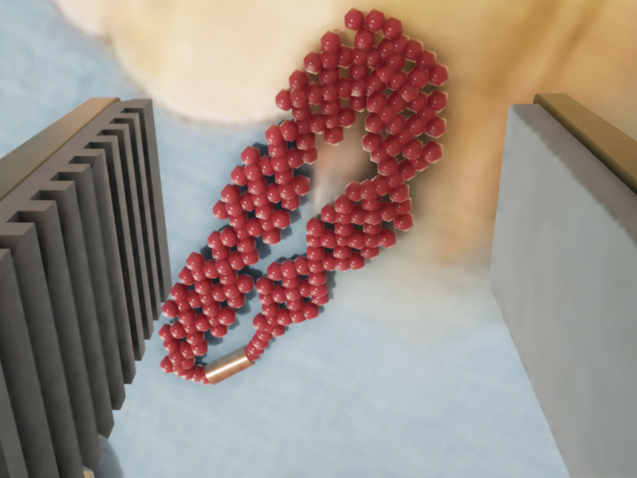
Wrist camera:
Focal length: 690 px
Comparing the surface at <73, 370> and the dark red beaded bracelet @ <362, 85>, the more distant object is the dark red beaded bracelet @ <362, 85>.
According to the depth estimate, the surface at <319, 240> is 11.9cm from the camera.
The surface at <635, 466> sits 4.5cm from the camera.
